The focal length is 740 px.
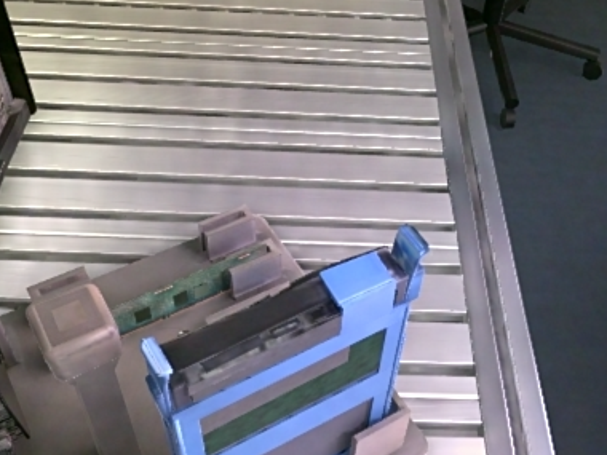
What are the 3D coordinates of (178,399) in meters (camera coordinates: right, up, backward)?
(-0.045, -0.063, -0.269)

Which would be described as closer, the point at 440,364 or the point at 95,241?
the point at 440,364

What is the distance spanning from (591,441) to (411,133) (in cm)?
95.8

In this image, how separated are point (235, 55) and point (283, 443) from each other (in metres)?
0.42

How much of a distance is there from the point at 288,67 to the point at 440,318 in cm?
28.6

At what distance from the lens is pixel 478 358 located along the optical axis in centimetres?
45.7

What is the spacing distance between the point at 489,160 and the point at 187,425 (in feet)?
1.25

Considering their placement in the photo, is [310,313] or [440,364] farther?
[440,364]

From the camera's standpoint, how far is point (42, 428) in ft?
1.36

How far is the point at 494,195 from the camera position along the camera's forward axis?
55.5 centimetres

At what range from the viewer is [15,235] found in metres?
0.52

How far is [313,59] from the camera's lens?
672 millimetres

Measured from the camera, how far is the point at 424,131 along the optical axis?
60.5cm

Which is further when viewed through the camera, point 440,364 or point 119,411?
point 440,364

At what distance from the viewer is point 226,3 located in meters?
0.73

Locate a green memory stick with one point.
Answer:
(141,312)

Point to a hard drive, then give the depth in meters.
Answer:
(334, 350), 0.303 meters

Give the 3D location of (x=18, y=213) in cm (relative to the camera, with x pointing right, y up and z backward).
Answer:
(-20.8, 1.0, -54.9)

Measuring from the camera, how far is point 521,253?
1.62 metres
